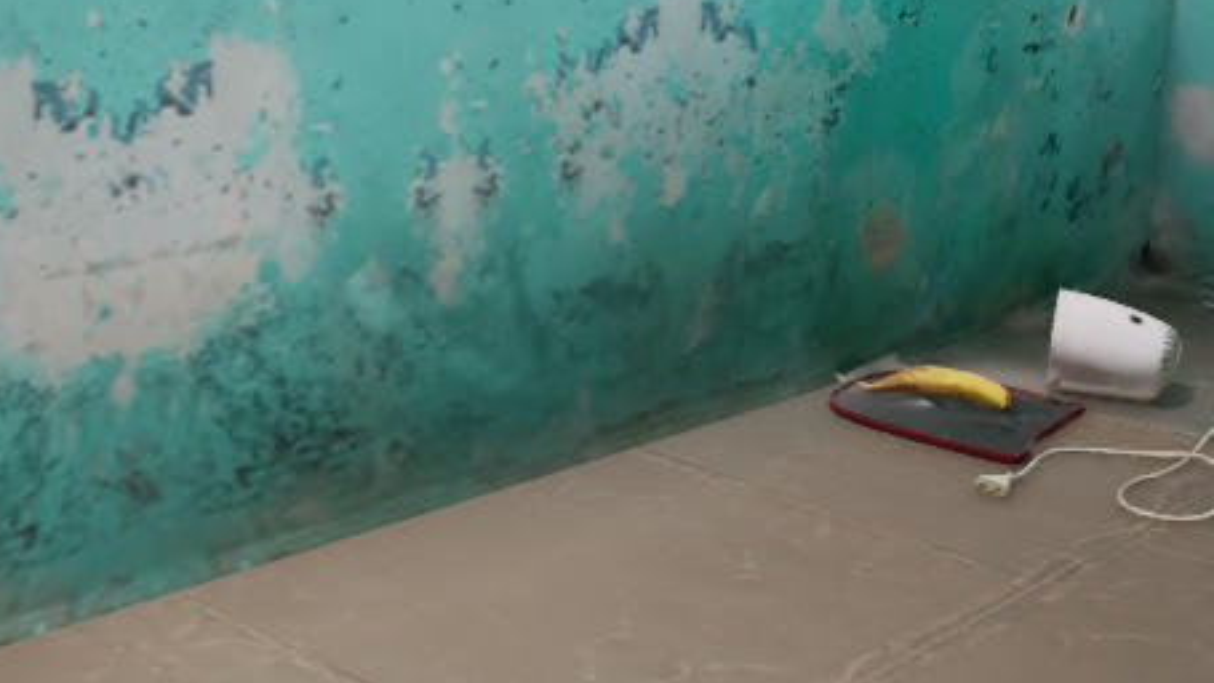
Give me the width of the white tapered cylinder at <1092, 340>, please. I need it in feet.
Answer:
about 0.5 ft
Tell me how far into the scene the white power cord at <993, 481> sits, measured from the camera. I need it in feet.
Answer:
about 6.8 ft
